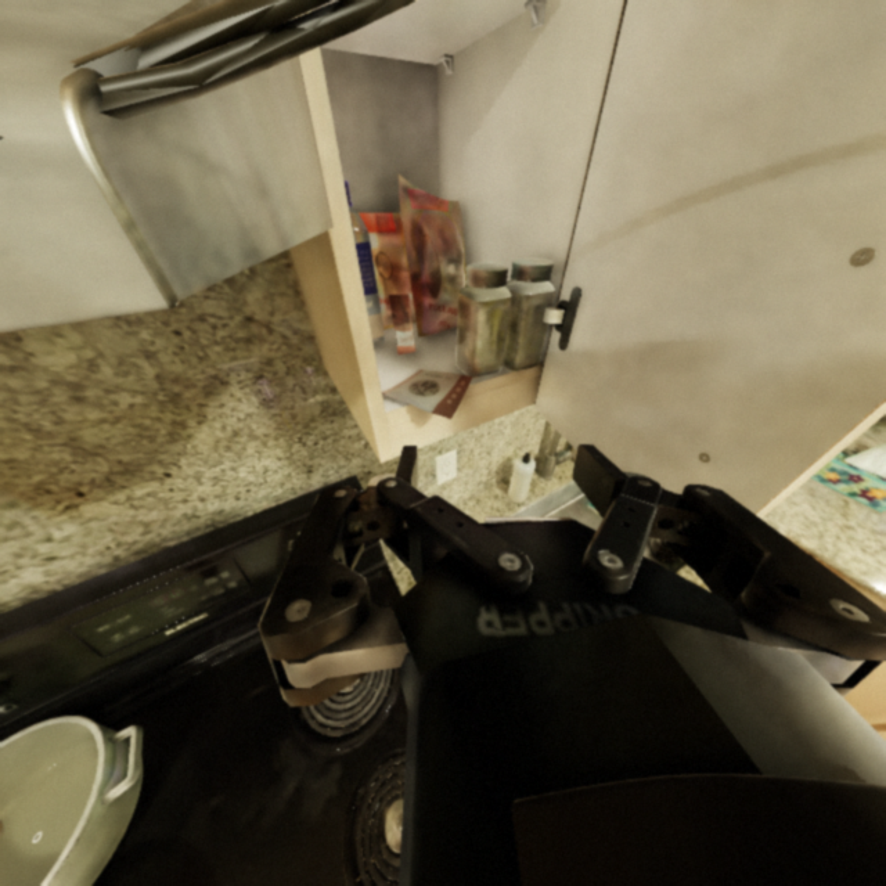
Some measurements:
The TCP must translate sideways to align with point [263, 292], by 0.286 m left.
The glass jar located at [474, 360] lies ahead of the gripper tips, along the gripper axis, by 0.198 m.
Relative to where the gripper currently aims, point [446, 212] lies 0.024 m left and 0.204 m up.
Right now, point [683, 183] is 0.222 m from the gripper tips.
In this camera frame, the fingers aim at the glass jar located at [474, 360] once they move up.
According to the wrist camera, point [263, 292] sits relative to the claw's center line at 0.104 m up.
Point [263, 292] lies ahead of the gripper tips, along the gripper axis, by 0.316 m.
